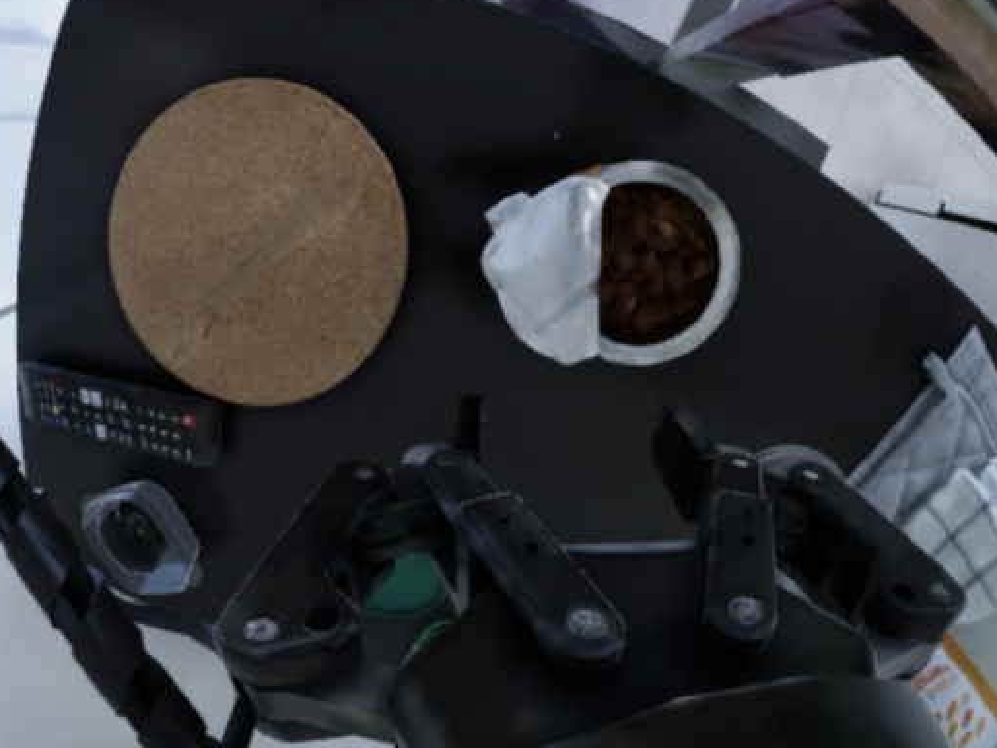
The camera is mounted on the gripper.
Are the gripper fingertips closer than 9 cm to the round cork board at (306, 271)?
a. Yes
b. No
b.
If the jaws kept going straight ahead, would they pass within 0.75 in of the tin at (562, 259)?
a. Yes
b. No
b.
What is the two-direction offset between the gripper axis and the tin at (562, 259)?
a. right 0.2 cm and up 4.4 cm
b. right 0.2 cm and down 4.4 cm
a.
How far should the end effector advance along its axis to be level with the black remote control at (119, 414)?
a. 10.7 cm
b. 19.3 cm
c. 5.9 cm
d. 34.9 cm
a.
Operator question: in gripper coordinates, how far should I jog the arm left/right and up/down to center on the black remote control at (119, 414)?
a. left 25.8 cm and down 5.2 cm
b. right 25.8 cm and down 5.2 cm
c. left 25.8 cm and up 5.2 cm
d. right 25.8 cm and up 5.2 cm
a.
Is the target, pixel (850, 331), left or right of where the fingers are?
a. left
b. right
b.
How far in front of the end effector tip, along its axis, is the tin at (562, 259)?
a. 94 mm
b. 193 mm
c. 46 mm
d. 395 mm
c.
